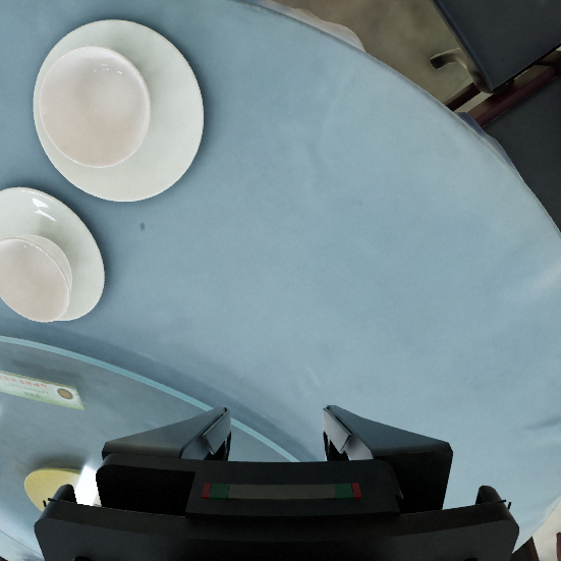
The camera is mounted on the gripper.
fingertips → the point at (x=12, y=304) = 0.449 meters
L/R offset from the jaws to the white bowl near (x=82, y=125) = Left 0.191 meters
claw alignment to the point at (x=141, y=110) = Left 0.130 meters, then up 0.159 meters
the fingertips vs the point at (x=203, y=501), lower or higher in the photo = Higher
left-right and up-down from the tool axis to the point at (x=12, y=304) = Left 0.319 meters, then down 0.051 meters
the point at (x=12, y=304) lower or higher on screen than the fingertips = Higher
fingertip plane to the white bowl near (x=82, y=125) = 0.264 meters
